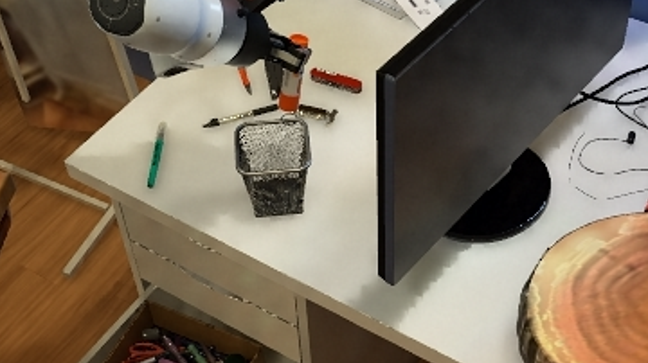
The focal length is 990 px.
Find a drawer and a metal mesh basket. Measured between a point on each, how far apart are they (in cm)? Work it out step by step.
Drawer: pixel (161, 274), depth ≈ 160.8 cm
Metal mesh basket: pixel (287, 198), depth ≈ 142.4 cm
Gap in the image plane ≈ 24.1 cm
Depth gap = 160.8 - 142.4 = 18.4 cm
Total distance = sqrt(gap in the image plane^2 + depth gap^2) = sqrt(24.1^2 + 18.4^2) = 30.3 cm
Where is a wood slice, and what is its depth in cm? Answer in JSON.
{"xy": [596, 331], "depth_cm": 117.6}
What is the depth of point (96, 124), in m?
2.455
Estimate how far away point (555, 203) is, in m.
1.389
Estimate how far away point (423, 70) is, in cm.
98.2
